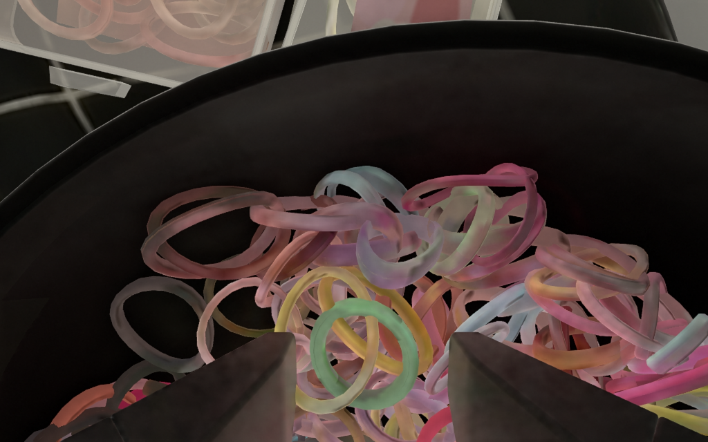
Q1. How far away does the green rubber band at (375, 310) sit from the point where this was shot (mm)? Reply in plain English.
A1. The green rubber band at (375, 310) appears at a camera distance of 96mm.

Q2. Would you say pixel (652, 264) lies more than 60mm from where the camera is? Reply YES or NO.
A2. YES

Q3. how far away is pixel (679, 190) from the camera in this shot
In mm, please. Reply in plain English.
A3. Measured from the camera, pixel (679, 190) is 93mm away.

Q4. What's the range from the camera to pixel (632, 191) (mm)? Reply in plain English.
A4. The estimated depth of pixel (632, 191) from the camera is 99mm.

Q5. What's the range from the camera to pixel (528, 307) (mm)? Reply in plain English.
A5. Pixel (528, 307) appears at a camera distance of 106mm.

